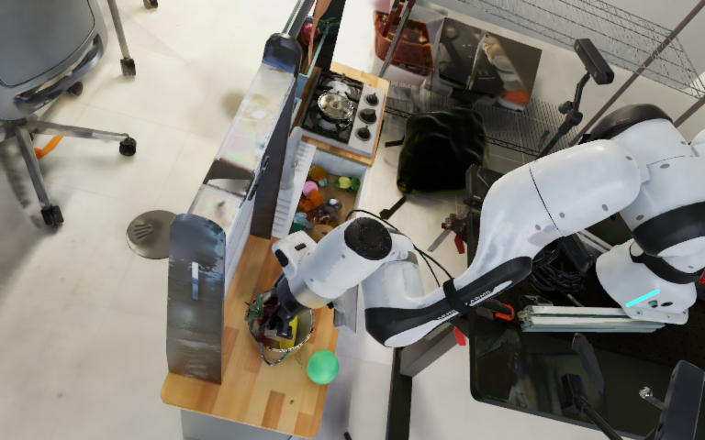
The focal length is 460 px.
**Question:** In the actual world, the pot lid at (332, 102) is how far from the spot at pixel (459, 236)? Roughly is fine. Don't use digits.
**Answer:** fifty-one centimetres

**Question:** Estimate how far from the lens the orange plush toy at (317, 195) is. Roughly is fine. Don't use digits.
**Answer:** one hundred twenty-four centimetres

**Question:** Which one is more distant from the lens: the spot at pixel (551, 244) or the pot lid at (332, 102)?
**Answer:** the pot lid at (332, 102)

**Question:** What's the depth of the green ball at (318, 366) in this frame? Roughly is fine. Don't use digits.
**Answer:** eighty-eight centimetres

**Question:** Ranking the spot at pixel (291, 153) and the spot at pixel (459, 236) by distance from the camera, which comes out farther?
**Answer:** the spot at pixel (459, 236)

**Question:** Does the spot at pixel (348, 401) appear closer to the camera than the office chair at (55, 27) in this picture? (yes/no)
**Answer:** no

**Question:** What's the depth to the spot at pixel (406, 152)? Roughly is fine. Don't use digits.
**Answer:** two hundred eight centimetres

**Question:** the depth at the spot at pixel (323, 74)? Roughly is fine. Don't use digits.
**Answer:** one hundred forty-one centimetres

